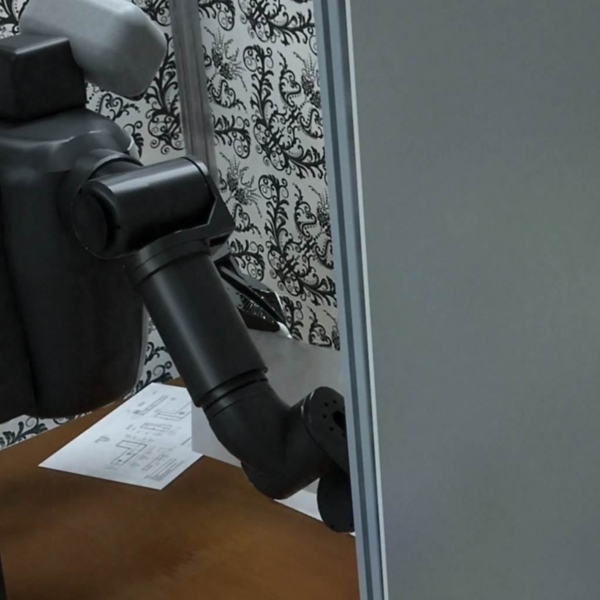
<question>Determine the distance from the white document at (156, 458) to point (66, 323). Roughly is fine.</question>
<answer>About 0.6 m</answer>
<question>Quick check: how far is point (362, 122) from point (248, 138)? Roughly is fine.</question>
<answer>About 1.4 m</answer>
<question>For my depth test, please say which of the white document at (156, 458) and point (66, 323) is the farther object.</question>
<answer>The white document at (156, 458)</answer>
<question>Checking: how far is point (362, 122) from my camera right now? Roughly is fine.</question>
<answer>About 1.5 m</answer>
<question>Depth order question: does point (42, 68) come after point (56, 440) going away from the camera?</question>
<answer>No</answer>
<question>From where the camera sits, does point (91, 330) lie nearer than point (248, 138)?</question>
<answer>Yes</answer>
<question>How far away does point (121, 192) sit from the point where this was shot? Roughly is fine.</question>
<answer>About 2.0 m</answer>
